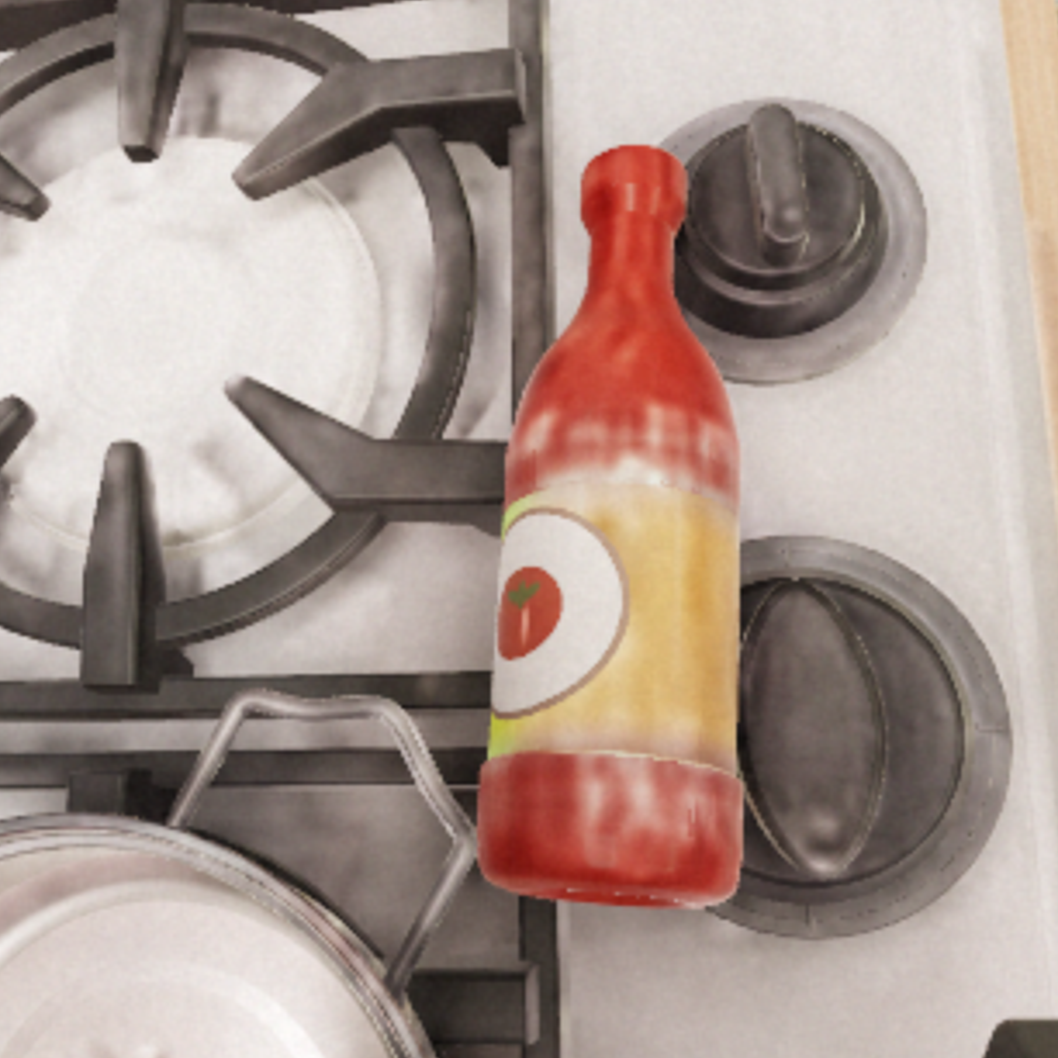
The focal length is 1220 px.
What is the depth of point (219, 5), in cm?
21.1
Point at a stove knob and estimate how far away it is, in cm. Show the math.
Location: (796, 198)
Edges: (767, 338), (798, 121)
Apparent size = √((798 − 767)² + (338 − 121)²) = 219 px
Actual size ≈ 3.2 cm
Distance = focal length × actual size / apparent size = 1220 × 3.2 / 219 = 17.8 cm
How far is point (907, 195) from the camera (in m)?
0.19
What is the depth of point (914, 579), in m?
0.18
